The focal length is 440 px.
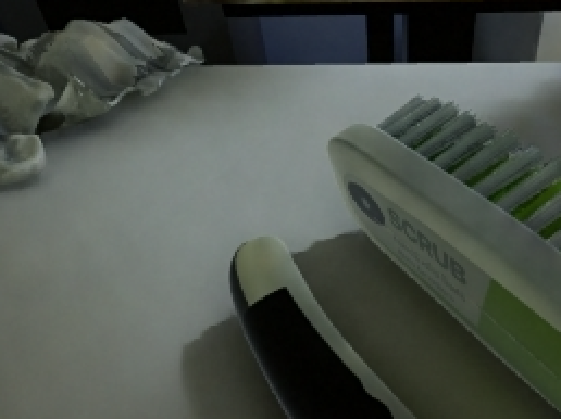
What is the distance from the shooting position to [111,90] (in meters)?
0.243

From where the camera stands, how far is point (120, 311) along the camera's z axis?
11.9cm

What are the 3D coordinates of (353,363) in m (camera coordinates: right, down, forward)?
(0.013, 0.026, 0.072)

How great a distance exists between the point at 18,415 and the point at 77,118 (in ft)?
0.455

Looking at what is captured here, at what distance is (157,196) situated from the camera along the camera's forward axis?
0.162 metres

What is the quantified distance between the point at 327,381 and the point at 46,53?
0.716ft

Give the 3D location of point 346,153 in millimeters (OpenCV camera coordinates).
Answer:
(17, -12, 100)

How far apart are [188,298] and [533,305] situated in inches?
3.29

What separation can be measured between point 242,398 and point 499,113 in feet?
0.526

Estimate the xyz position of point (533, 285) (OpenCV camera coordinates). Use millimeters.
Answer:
(38, 11, 57)

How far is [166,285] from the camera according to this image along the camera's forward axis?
0.124m

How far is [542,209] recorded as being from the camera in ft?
0.222

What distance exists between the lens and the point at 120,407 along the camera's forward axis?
0.096 metres

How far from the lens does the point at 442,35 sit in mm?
556

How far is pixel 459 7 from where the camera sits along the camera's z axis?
0.527 metres

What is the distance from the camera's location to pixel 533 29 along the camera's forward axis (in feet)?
3.984
